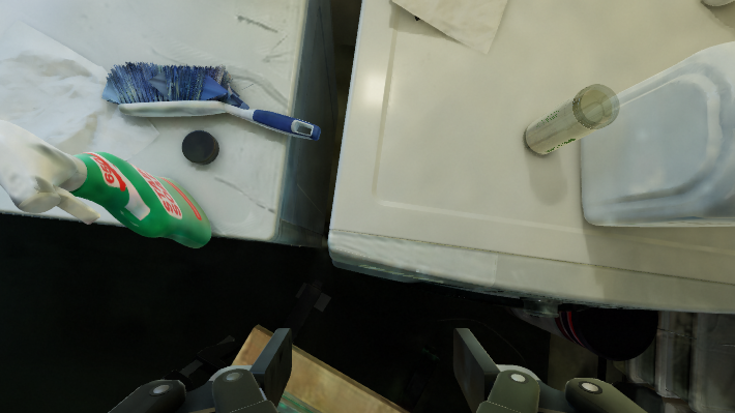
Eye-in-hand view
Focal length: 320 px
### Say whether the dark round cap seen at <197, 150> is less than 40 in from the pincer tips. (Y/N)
Y

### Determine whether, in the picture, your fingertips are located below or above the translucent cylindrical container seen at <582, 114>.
below

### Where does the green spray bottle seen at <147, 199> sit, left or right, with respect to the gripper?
left

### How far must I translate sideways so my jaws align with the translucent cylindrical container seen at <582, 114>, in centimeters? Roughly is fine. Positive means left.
-22

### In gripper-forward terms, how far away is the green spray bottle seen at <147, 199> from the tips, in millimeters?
204

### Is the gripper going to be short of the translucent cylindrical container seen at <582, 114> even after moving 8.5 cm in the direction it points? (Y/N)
Y

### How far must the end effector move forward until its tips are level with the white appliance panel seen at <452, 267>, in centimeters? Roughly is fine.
26

